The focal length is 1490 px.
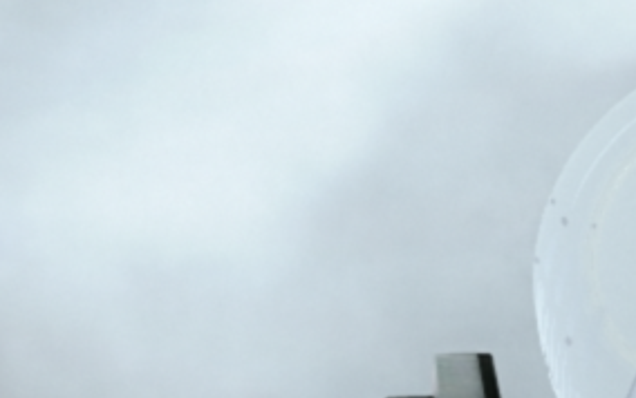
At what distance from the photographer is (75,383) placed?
23.8cm

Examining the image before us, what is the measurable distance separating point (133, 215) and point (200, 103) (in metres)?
0.021

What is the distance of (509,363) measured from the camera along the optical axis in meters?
0.241

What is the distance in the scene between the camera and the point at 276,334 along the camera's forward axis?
23.7cm

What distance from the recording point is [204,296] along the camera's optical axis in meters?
0.235

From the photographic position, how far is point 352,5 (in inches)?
8.80

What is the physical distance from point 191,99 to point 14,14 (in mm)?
29

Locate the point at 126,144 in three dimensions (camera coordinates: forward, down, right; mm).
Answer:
(228, -8, -29)

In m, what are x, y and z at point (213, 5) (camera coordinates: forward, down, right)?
(0.223, -0.029, -0.016)

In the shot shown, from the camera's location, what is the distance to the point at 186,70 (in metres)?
0.225

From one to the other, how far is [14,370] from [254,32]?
0.219 ft

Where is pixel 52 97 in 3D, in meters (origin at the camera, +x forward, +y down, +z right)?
(0.225, -0.015, -0.040)

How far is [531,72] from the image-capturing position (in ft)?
0.747

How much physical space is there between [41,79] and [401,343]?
0.231 feet

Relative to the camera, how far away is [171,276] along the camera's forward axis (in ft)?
0.767

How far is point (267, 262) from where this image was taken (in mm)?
234
